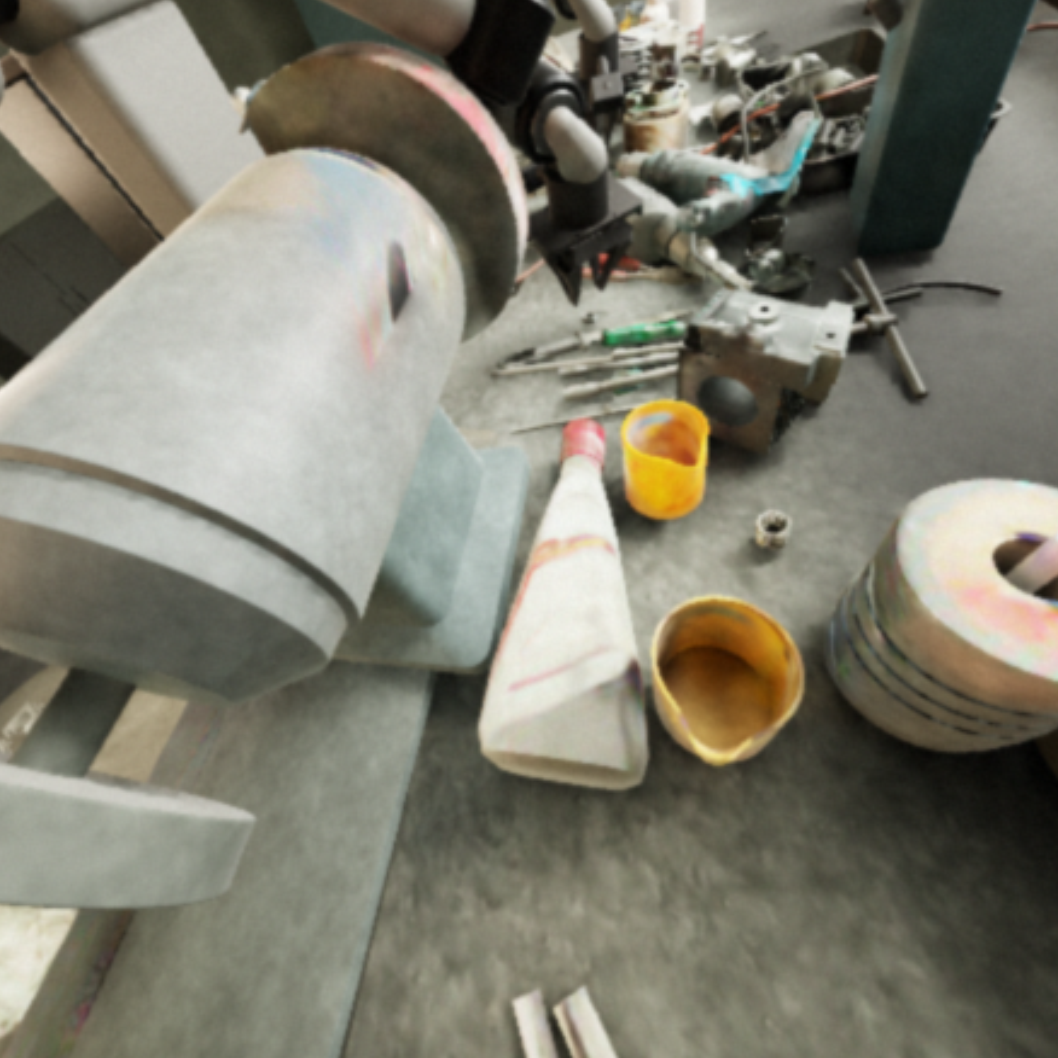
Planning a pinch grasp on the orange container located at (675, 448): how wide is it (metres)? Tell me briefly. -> I'd estimate 0.056m.
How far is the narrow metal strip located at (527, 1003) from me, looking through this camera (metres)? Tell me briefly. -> Around 0.242m.
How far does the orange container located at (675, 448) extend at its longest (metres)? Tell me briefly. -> Probably 0.090m.
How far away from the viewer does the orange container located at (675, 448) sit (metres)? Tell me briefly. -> About 0.401m.
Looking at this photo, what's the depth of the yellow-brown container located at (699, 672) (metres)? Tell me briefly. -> Its depth is about 0.313m.
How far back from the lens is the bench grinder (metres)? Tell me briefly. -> The depth is 0.193m.
